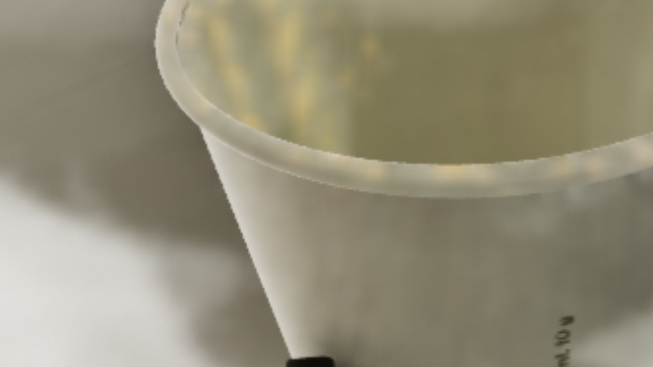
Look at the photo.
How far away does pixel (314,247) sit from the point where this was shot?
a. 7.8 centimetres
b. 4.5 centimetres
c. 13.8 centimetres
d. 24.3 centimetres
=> c. 13.8 centimetres
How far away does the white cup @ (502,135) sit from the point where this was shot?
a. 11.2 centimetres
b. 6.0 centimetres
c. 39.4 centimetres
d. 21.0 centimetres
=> d. 21.0 centimetres
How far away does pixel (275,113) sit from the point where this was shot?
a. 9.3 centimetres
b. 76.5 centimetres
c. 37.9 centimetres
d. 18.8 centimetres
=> d. 18.8 centimetres
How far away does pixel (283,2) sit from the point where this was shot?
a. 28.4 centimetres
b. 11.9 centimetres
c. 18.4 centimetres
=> c. 18.4 centimetres
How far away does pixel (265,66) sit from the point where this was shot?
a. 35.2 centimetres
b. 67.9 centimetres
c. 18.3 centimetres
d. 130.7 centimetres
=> c. 18.3 centimetres
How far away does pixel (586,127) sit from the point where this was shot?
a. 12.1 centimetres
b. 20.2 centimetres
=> b. 20.2 centimetres
